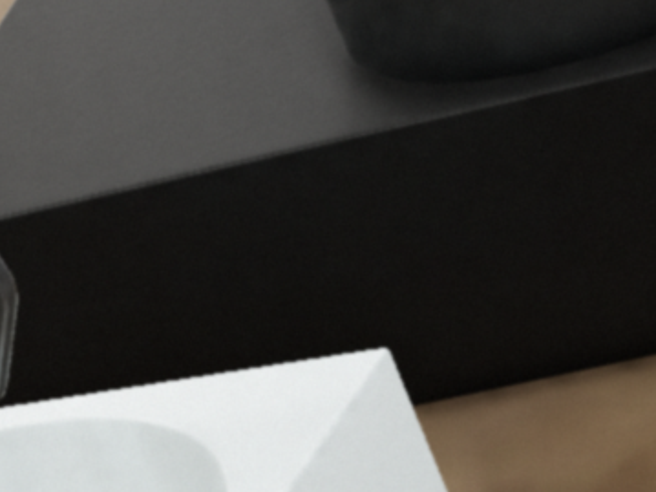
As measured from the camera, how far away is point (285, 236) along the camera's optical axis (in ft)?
2.222

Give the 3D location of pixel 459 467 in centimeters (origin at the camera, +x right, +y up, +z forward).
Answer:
(1.2, -2.1, 66.8)

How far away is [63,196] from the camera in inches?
26.90

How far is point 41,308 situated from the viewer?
0.688 m

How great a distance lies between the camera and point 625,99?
26.01 inches

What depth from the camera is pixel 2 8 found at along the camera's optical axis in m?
0.825

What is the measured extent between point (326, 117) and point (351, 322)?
0.065 ft

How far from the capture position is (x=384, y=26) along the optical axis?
675mm

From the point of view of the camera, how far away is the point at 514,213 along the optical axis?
669mm

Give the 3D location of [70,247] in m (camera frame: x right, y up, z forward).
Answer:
(-0.025, 0.000, 0.684)

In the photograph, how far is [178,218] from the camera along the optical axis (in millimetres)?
679

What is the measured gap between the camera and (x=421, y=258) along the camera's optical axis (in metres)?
0.675

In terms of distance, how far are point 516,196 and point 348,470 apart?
61 millimetres

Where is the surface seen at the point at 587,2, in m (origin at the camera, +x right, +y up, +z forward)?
(0.024, 0.023, 0.663)

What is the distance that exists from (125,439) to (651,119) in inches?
2.44
